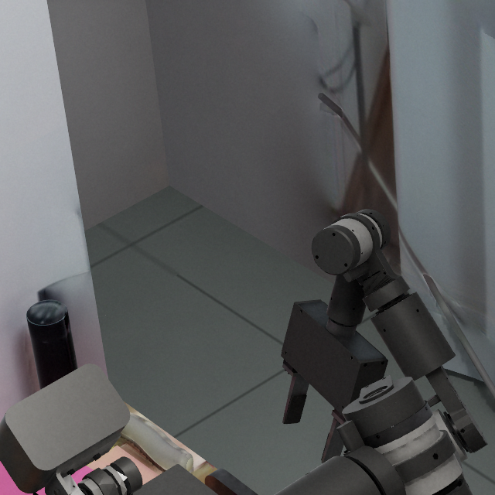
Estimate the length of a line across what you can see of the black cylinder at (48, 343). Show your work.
Real size ≈ 5.8 cm
Edge pixels: (31, 346), (72, 339)
Apparent size = √((72 − 31)² + (346 − 339)²) = 42 px
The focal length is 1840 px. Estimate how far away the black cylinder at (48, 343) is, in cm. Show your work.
Distance = focal length × real size ÷ apparent size = 1840 × 5.8 ÷ 42 = 254.1 cm
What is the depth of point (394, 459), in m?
1.935
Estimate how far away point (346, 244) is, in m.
2.220
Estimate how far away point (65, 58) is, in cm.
413.5
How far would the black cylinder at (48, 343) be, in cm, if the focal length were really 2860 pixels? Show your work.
Distance = focal length × real size ÷ apparent size = 2860 × 5.8 ÷ 42 = 395.0 cm
